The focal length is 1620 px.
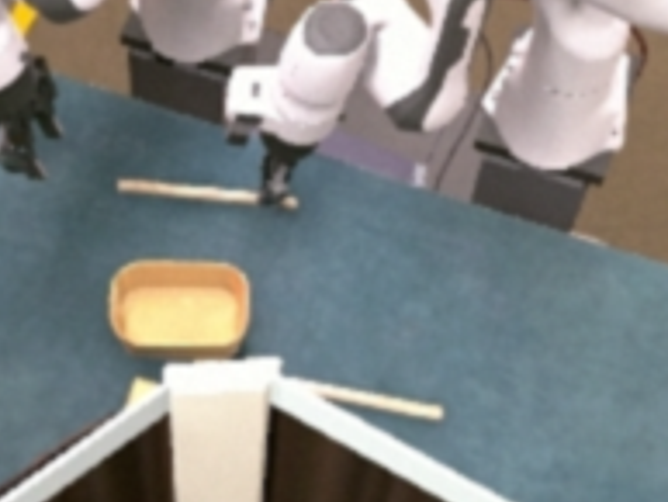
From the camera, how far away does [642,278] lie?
2082 millimetres

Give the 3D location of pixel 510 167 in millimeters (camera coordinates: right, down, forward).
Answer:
(228, -108, 2159)

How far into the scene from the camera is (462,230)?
2101 mm

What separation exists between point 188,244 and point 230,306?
0.11m

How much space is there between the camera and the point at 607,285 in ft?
6.80

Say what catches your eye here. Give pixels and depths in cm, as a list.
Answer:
- tan container (185, 309): 200.7 cm

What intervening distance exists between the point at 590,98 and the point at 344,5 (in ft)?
1.29

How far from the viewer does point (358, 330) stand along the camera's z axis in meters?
2.02

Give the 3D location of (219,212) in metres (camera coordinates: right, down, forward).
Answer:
(-0.147, -0.050, 2.091)

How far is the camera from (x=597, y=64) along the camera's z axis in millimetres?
1973

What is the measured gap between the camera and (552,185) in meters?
2.16

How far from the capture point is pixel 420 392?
6.506ft

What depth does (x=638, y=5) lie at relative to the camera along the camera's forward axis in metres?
1.84
